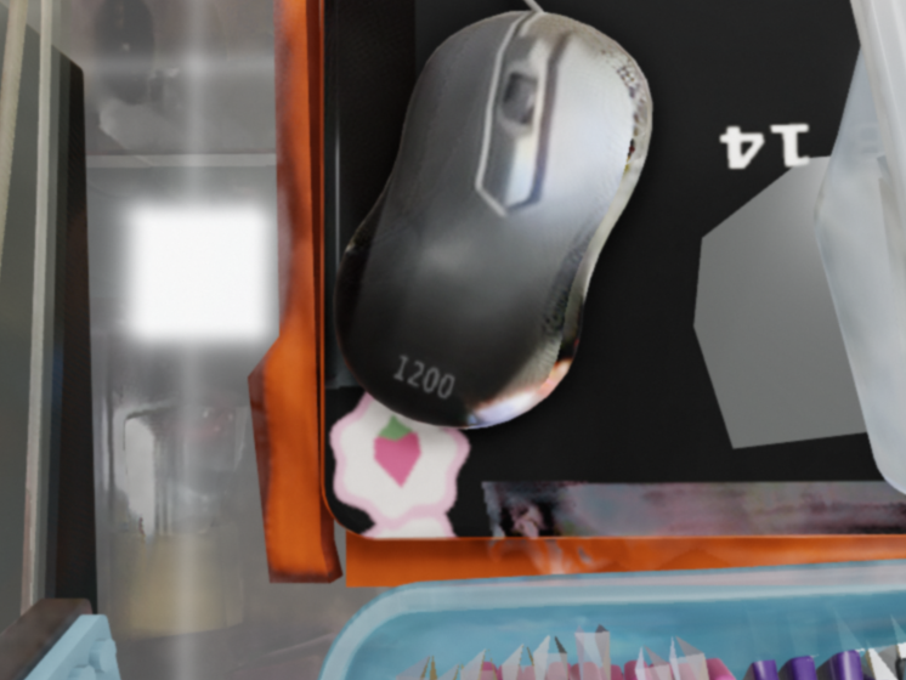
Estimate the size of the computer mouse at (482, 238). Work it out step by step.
True span ≈ 12.2 cm
Edges: (417, 421), (563, 16)
Apparent span = √((563 − 417)² + (421 − 16)²) = 431 px
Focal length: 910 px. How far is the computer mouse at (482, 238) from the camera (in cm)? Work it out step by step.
Depth = focal length × true span / apparent span = 910 × 12.2 / 431 = 25.8 cm
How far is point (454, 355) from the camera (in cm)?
24.5
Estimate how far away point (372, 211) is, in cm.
25.4
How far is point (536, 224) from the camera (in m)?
0.25
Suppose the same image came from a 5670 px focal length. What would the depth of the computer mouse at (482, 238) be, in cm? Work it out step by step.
Depth = focal length × true span / apparent span = 5670 × 12.2 / 431 = 160.5 cm
